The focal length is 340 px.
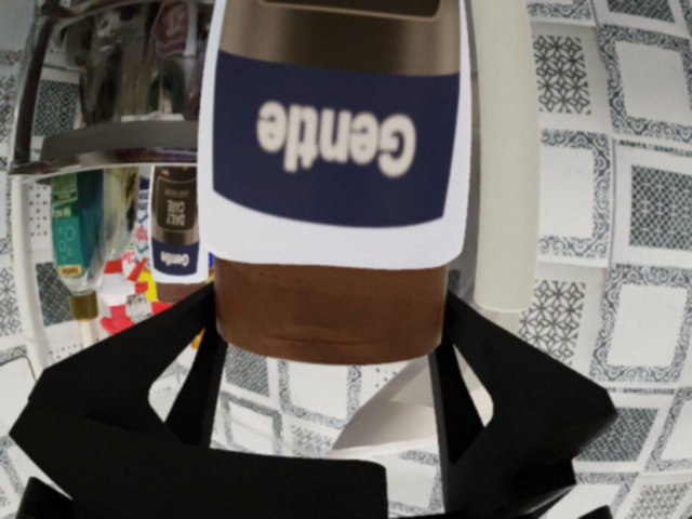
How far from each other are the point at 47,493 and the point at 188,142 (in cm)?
36.3

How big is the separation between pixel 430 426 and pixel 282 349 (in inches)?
8.52

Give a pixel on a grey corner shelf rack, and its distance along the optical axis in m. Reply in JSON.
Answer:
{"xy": [117, 144], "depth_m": 0.297}

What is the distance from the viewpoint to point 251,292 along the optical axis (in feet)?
0.292

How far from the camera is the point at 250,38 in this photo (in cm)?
7.4

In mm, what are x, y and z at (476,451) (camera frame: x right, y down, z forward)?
(32, 47, 71)

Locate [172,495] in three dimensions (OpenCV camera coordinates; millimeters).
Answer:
(-26, 35, 37)

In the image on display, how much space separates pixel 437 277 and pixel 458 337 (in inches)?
0.70

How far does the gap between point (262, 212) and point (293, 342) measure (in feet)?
0.114

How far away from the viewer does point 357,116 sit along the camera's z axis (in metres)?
0.074

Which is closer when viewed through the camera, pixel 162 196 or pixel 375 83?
pixel 375 83

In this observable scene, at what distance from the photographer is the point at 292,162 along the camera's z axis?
0.077 meters

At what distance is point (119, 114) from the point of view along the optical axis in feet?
1.134

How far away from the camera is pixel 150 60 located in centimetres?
34.0

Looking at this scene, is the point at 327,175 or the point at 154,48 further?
the point at 154,48

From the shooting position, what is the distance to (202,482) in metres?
0.039

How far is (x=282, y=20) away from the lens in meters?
0.071

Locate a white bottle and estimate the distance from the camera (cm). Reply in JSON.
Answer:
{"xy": [291, 222], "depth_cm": 7.9}

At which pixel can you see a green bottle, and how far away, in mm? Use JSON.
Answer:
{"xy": [81, 274], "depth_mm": 326}

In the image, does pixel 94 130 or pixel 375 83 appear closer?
pixel 375 83
